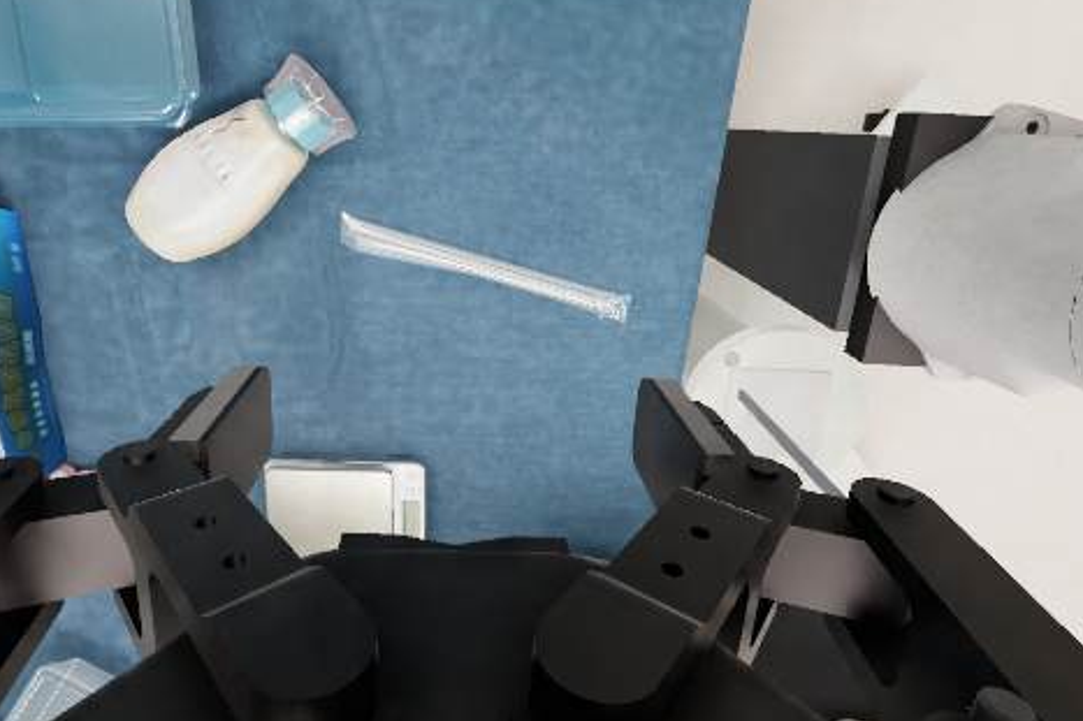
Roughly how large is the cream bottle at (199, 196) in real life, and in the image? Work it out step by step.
True size ≈ 11.5 cm
Edges: (148, 247), (273, 123)
Size in pixels = √((273 − 148)² + (247 − 123)²) = 176 px
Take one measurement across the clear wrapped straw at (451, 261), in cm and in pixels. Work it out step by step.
True size ≈ 21.0 cm
Edges: (340, 229), (628, 312)
Size in pixels = √((628 − 340)² + (312 − 229)²) = 300 px
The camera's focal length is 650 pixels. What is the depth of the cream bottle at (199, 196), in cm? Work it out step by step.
Depth = focal length × true size ÷ size in pixels = 650 × 11.5 ÷ 176 = 42.5 cm
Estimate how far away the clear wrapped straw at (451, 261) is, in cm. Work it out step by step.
Depth = focal length × true size ÷ size in pixels = 650 × 21.0 ÷ 300 = 45.5 cm
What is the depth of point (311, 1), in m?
0.417
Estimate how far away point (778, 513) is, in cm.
9.5
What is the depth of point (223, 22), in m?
0.421
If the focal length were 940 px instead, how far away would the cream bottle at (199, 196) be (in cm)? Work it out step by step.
Depth = focal length × true size ÷ size in pixels = 940 × 11.5 ÷ 176 = 61.4 cm
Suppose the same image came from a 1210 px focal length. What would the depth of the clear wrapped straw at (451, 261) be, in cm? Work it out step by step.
Depth = focal length × true size ÷ size in pixels = 1210 × 21.0 ÷ 300 = 84.7 cm
